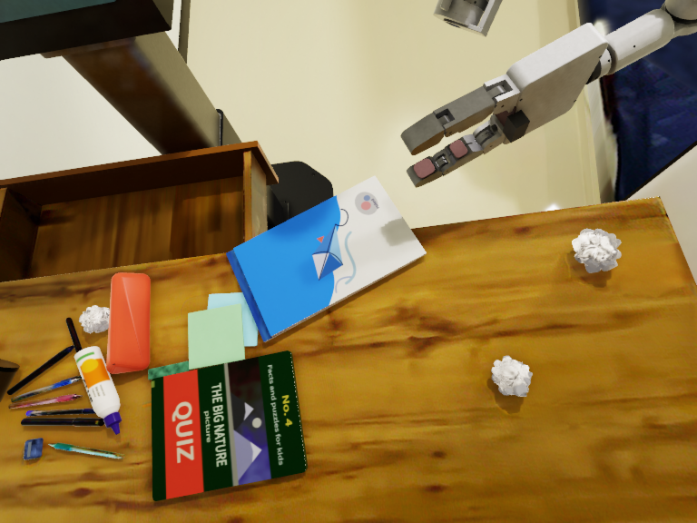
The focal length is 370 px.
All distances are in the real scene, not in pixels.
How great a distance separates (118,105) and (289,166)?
0.780 m

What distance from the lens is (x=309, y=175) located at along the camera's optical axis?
4.621 feet

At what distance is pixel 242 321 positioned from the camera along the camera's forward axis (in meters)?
0.634

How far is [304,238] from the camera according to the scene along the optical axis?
66.1 centimetres

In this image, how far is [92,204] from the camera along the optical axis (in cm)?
89.5

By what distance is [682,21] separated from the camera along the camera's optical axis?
21.02 inches

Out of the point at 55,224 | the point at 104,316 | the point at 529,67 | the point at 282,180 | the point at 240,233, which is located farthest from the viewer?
the point at 282,180

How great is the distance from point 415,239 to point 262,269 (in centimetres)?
27.1

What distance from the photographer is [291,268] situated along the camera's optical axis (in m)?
0.643

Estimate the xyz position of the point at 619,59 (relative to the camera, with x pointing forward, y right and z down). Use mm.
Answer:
(536, 393, -293)

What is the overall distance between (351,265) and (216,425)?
0.332 metres

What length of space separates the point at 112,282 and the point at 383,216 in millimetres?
479

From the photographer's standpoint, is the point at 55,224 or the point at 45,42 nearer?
the point at 45,42

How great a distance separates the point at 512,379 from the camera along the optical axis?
52.9cm

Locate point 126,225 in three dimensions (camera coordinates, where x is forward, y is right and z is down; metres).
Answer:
(0.866, -0.520, -0.084)

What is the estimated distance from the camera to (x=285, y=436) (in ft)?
1.844

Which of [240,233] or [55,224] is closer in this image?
[240,233]
